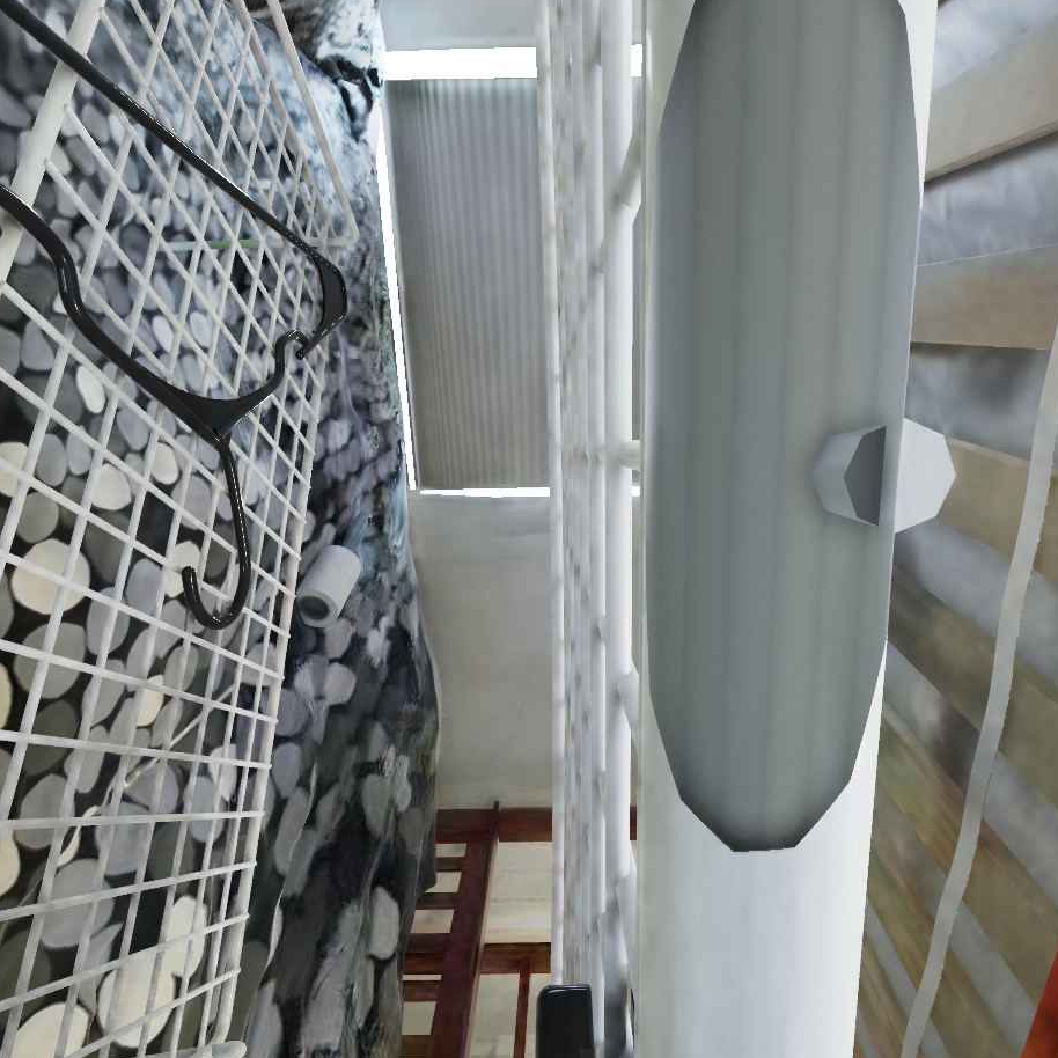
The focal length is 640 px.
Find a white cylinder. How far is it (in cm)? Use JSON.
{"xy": [344, 568], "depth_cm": 86.4}
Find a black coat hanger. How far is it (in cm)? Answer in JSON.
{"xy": [199, 416], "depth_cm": 30.8}
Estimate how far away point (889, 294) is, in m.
0.02
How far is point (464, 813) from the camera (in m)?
1.60
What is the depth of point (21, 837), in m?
0.39
